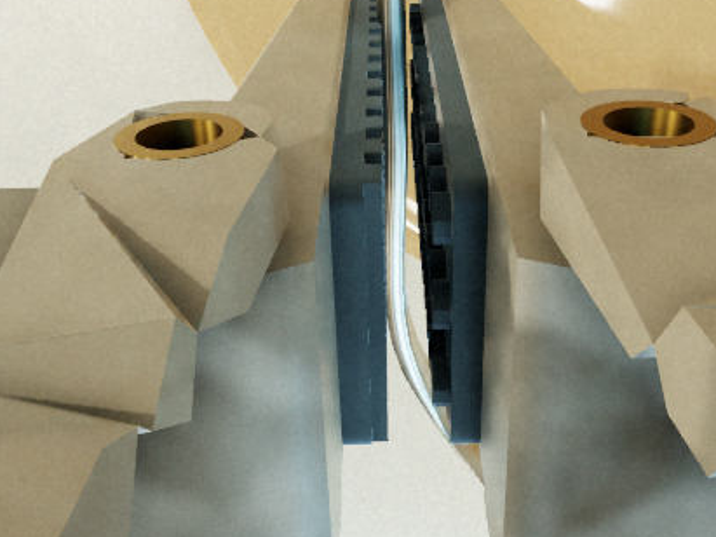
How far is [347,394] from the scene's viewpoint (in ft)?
0.193

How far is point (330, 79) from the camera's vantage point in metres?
0.066

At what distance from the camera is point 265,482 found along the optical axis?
4.6cm

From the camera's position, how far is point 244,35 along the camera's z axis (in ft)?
0.657

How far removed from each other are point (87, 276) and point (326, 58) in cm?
4.3

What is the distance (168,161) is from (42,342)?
14 millimetres

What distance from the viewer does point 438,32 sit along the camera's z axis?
80mm

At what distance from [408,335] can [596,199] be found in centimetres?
7.8

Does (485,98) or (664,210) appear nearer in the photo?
(664,210)

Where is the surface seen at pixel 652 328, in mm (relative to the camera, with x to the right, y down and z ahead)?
(10, 2, 31)

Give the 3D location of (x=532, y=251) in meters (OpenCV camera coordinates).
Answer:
(0.008, -0.001, 0.041)

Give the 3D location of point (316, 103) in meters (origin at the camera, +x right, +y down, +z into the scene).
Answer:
(-0.003, -0.011, 0.062)

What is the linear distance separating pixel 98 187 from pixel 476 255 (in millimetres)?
24

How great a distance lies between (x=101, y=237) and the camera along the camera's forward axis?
3.4cm

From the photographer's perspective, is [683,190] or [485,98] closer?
[683,190]

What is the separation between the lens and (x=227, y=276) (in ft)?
0.110

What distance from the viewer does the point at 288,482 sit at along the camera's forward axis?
46 millimetres

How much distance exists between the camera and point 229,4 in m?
0.198

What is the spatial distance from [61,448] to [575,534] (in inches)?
1.24

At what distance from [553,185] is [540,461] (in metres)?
0.014
